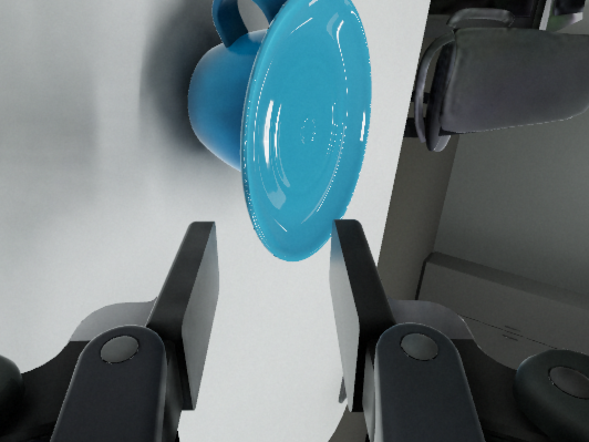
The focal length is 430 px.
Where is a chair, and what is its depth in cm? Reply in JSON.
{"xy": [509, 92], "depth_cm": 145.0}
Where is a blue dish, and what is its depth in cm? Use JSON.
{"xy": [318, 90], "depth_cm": 16.2}
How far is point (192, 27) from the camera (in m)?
0.157
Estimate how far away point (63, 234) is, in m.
0.133
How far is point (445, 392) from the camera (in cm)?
5.4
